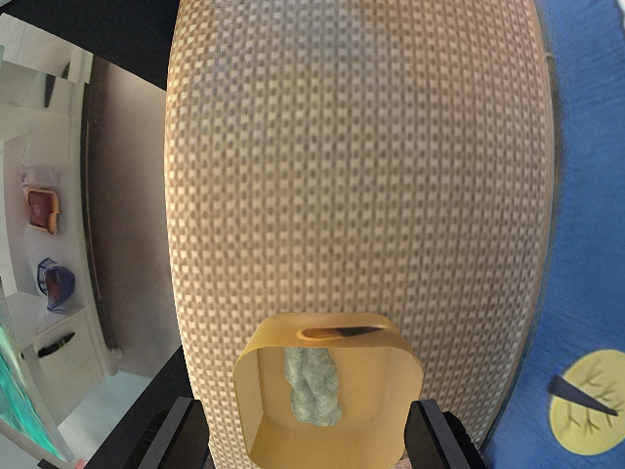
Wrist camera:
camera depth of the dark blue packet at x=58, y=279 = 24.2 inches
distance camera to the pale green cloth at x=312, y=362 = 11.8 inches
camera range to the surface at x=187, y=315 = 13.0 inches
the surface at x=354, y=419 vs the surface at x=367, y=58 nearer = The surface at x=367, y=58
